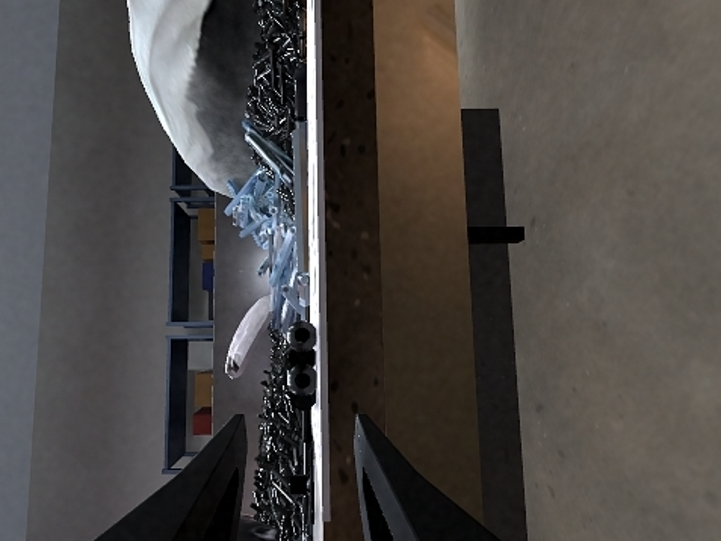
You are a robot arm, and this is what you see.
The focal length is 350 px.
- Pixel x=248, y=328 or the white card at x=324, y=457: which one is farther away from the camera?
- Pixel x=248, y=328
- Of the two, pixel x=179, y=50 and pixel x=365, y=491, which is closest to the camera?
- Pixel x=365, y=491
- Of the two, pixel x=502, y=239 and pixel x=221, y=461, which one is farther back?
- Pixel x=502, y=239
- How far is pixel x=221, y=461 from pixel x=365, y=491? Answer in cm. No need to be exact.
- 4 cm
